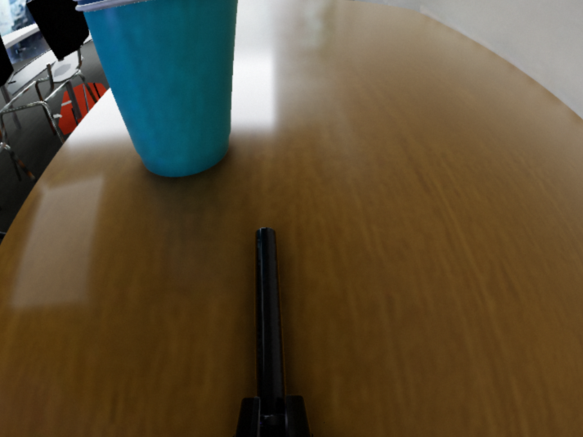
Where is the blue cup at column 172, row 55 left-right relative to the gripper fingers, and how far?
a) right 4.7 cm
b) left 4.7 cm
b) left 4.7 cm
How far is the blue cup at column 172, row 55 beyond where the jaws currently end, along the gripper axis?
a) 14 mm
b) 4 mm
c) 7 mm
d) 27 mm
d) 27 mm
